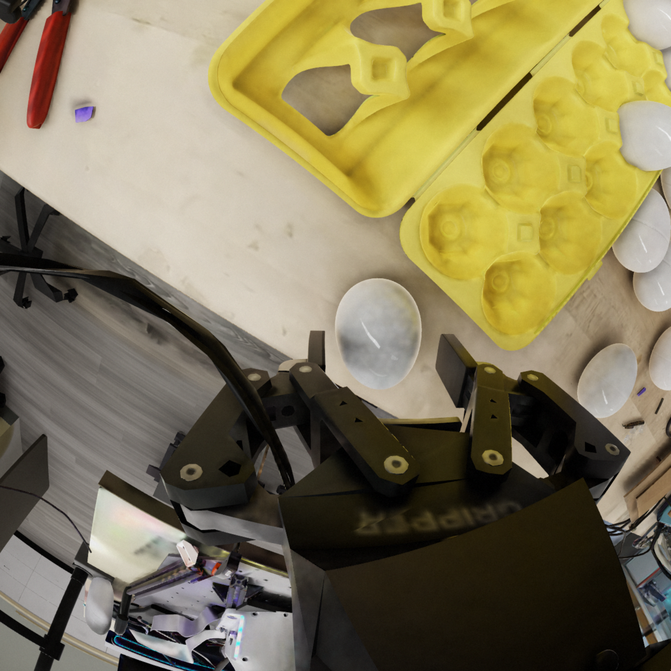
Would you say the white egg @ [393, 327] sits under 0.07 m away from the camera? No
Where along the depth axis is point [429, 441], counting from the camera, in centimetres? Roughly 8.9 cm
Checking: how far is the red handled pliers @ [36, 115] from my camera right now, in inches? Roughly 4.6 in
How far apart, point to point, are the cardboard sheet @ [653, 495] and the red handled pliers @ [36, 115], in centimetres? Roughly 76.5 cm
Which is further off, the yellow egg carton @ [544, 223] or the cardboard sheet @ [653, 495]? The cardboard sheet
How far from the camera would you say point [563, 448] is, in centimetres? Roughly 10.1 cm
